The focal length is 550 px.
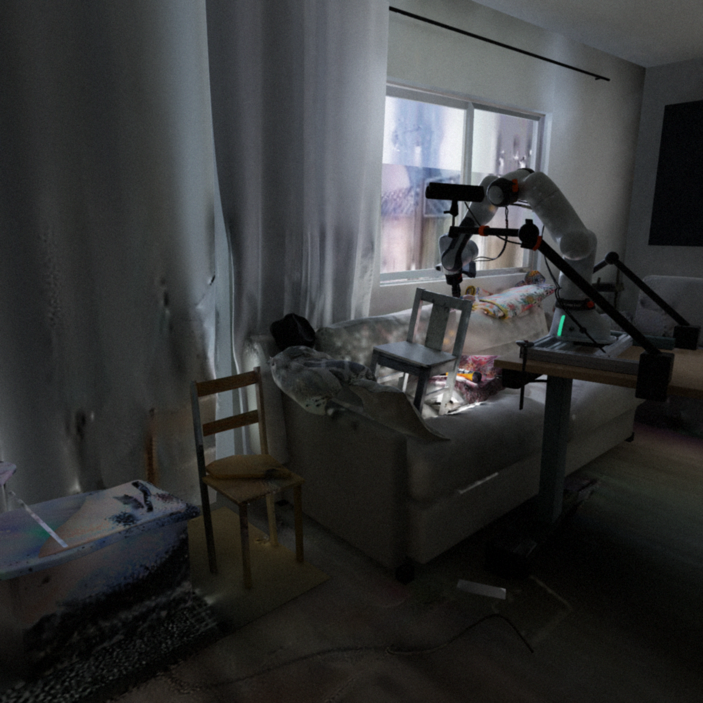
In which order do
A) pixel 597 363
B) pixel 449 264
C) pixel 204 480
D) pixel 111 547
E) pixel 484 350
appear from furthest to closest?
pixel 484 350
pixel 449 264
pixel 204 480
pixel 597 363
pixel 111 547

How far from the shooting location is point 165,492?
1844 millimetres

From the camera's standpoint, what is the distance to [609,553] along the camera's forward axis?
2.156 m

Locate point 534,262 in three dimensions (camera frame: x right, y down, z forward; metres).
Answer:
(1.293, -0.632, 3.905)

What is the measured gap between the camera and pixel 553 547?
2199 millimetres

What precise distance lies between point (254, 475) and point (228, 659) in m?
0.590

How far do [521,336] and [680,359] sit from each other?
1.400 m

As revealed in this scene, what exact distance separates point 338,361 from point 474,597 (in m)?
0.957

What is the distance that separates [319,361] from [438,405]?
60.7 centimetres

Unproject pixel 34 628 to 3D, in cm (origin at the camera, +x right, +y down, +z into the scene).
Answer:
(-86.6, 75.8, 150.8)

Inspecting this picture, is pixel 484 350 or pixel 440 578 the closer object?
pixel 440 578

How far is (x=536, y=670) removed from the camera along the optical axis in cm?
159.0

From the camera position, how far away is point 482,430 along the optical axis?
6.950ft

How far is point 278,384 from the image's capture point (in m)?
2.092

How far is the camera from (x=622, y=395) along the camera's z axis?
2841 millimetres

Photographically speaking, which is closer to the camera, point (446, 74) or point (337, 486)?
point (337, 486)

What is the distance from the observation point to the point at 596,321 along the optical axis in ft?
6.278
